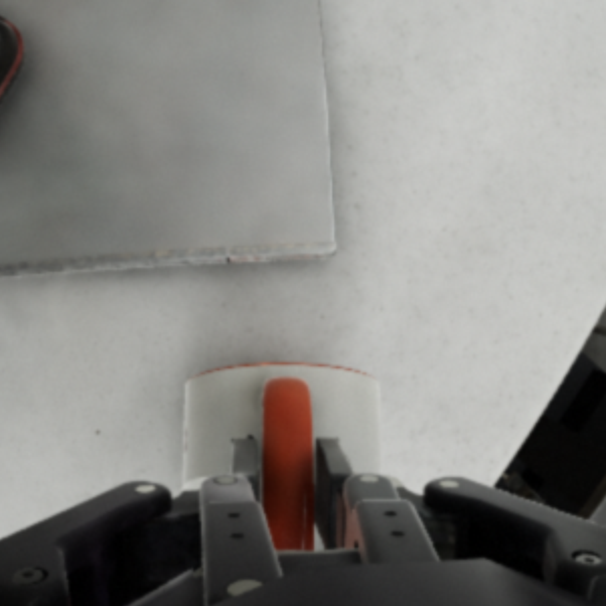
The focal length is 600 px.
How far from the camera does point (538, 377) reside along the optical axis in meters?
0.316

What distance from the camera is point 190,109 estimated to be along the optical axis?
27.1 centimetres

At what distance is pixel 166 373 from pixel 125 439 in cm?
4.3

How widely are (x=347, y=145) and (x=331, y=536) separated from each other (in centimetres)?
21.0

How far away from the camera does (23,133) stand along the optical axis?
0.869 ft

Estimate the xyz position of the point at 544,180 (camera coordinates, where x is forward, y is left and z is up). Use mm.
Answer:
(309, -134, 69)

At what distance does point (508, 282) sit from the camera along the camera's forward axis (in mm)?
311

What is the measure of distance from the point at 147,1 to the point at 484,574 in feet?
0.966

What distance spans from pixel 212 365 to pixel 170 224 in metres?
0.076

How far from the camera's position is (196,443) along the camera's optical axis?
218 millimetres

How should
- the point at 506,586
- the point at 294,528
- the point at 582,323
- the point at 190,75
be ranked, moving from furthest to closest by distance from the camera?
the point at 582,323, the point at 190,75, the point at 294,528, the point at 506,586

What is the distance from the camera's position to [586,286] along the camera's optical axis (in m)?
0.315

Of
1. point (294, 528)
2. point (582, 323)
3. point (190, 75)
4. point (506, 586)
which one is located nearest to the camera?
point (506, 586)

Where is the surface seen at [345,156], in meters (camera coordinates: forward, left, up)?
(0.300, -0.022, 0.075)

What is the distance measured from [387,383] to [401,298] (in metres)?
0.045

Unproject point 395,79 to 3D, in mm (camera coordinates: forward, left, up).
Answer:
(300, -50, 118)

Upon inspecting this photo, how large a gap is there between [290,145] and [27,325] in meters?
0.165

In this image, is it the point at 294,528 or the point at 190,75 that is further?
the point at 190,75

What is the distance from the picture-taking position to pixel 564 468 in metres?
0.753

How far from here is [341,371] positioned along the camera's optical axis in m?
0.220

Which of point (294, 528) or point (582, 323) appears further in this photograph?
point (582, 323)

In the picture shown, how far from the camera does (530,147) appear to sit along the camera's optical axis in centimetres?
30.8
